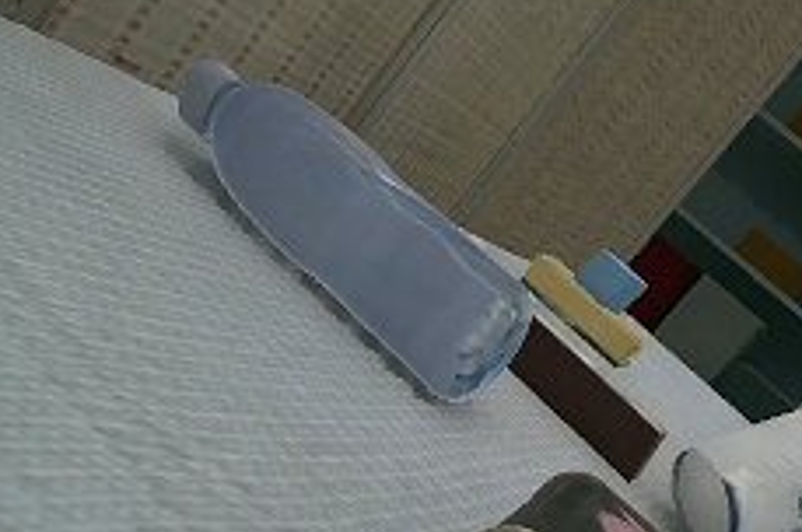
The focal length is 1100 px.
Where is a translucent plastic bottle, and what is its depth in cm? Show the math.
Pixel: (334, 197)
Endpoints: (215, 94), (507, 365)
Span in pixels = √((507 - 215)² + (365 - 94)²) = 398 px
Physical span ≈ 16.9 cm
Depth = focal length · physical span / span in pixels = 1100 · 16.9 / 398 = 46.7 cm
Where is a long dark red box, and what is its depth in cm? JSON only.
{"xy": [544, 372], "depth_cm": 59.0}
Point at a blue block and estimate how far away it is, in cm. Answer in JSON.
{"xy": [611, 281], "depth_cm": 91.6}
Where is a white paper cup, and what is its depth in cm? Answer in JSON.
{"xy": [733, 491], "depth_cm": 53.4}
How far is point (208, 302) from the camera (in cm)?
35.4
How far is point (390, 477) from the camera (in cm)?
34.0
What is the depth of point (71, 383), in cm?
24.8
